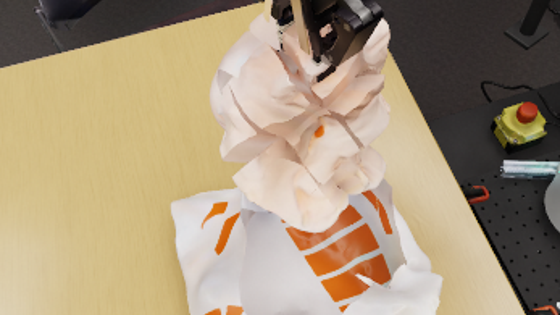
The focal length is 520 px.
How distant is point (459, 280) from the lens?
0.737 m

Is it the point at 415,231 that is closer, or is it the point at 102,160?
the point at 415,231

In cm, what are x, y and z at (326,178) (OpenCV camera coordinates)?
(4.4, 2.0, 49.2)

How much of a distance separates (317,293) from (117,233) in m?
0.321

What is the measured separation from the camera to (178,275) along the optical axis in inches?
30.20

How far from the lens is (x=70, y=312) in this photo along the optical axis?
750 millimetres

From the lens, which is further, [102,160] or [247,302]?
[102,160]

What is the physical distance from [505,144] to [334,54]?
71.0 centimetres

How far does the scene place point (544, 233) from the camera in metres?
0.897

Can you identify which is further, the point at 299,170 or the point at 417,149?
the point at 417,149

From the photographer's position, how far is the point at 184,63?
0.969 metres

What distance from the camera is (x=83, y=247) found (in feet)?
2.620

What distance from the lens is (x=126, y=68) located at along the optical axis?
97.3cm

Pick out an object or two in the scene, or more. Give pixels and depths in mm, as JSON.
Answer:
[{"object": "pale pink cloth", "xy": [291, 157], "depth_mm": 482}, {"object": "emergency stop", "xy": [526, 120], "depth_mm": 941}]

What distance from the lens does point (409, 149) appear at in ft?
2.782

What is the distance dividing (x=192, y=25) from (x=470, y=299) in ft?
2.266

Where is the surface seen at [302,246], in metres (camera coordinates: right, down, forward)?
(0.033, 0.129, 0.763)

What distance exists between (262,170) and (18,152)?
0.607 meters
